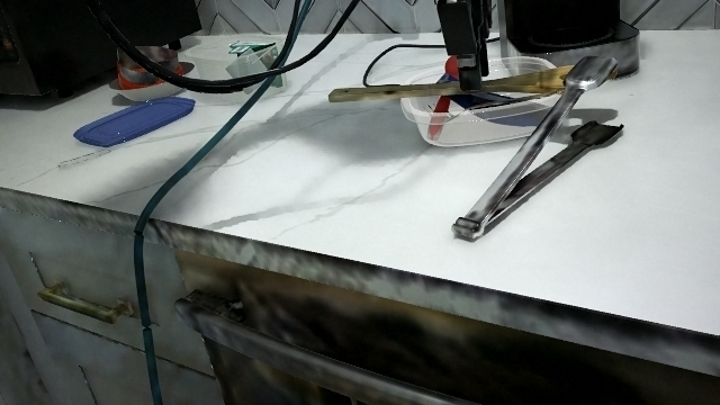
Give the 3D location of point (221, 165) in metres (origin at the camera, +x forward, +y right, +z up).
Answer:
(0.790, -0.154, 0.041)

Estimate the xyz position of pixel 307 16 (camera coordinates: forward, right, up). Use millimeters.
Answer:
(1289, -95, 338)

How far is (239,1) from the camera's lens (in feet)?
4.478

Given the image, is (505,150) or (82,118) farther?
(82,118)

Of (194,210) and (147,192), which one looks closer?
(194,210)

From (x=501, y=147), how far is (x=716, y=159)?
0.192 metres

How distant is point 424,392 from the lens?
0.545 m

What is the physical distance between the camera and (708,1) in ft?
3.006

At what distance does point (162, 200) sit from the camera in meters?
0.730

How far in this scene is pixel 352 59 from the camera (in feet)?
3.608

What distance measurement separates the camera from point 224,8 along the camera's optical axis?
139.4 cm

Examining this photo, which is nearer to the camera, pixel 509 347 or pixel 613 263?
pixel 613 263

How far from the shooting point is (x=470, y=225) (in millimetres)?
556

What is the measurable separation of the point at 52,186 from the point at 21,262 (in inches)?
8.02

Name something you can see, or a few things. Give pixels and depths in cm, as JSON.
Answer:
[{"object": "blue plastic lid", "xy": [146, 122], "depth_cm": 96.2}, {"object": "teal cable", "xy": [143, 312], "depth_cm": 67.9}, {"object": "wooden spatula", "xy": [510, 83], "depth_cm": 71.1}]

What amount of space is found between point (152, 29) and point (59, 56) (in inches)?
7.75

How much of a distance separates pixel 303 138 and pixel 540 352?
40.3cm

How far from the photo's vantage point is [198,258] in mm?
719
